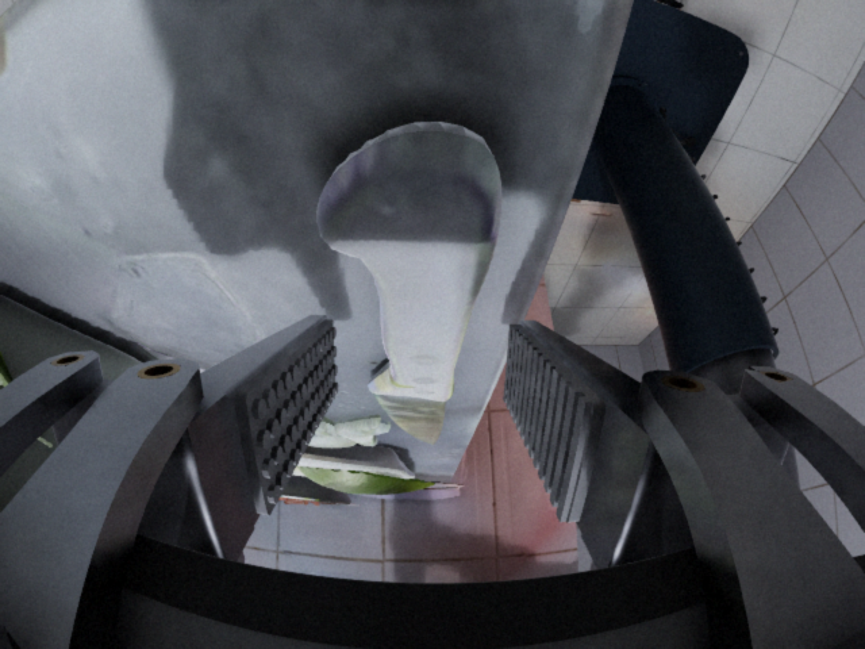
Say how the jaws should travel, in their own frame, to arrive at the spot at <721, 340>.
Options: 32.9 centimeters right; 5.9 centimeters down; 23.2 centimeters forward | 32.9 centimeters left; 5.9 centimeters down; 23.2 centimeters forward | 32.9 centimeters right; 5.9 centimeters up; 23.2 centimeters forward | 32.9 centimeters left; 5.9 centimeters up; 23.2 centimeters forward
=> 32.9 centimeters right; 5.9 centimeters down; 23.2 centimeters forward
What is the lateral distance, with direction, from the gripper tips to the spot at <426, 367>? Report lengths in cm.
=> 0.1 centimeters right
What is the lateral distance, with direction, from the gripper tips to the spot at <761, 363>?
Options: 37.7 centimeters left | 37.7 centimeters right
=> 37.7 centimeters right
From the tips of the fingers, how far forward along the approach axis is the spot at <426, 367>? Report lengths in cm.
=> 1.3 centimeters
